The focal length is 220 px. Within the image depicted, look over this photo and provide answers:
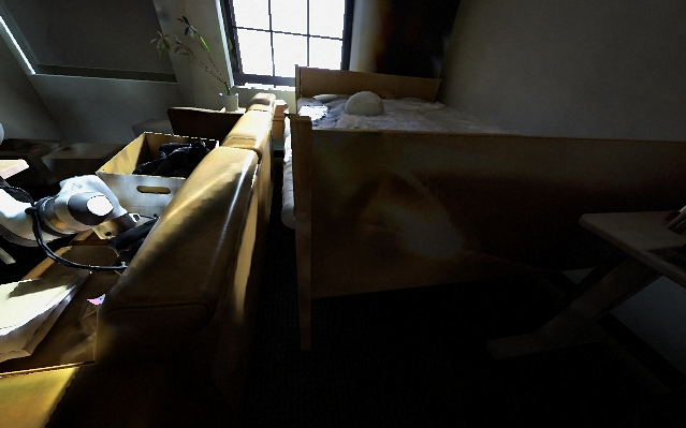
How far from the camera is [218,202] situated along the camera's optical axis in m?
0.484

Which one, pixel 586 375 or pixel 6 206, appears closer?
pixel 6 206

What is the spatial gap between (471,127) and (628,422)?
1.568 m

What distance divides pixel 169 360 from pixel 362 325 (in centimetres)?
95.1

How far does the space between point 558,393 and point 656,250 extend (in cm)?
81.8

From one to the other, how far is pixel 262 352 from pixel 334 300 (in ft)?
1.406

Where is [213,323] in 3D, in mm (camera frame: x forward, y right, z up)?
(347, -202, -170)

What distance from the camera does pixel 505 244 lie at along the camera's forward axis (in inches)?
33.55

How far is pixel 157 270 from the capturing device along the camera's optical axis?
33.2cm

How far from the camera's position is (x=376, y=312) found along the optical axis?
123.4 centimetres

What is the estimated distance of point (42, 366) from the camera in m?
0.531

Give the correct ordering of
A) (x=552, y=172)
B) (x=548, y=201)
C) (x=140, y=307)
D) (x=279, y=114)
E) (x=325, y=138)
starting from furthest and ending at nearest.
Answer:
(x=279, y=114) → (x=548, y=201) → (x=552, y=172) → (x=325, y=138) → (x=140, y=307)

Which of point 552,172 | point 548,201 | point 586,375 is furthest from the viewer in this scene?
point 586,375

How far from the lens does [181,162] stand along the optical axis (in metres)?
1.012

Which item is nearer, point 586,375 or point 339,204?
point 339,204

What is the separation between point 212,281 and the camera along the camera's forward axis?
337 millimetres

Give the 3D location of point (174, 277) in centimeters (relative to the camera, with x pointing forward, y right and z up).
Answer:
(32.7, -24.7, -9.3)

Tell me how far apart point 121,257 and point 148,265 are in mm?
515

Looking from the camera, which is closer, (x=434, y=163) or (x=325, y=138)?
(x=325, y=138)

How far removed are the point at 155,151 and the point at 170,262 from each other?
108.6 cm

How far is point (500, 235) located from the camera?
817 millimetres

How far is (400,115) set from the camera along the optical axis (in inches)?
69.25

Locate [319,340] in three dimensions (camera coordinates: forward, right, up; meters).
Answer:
(1.088, -0.116, -0.617)
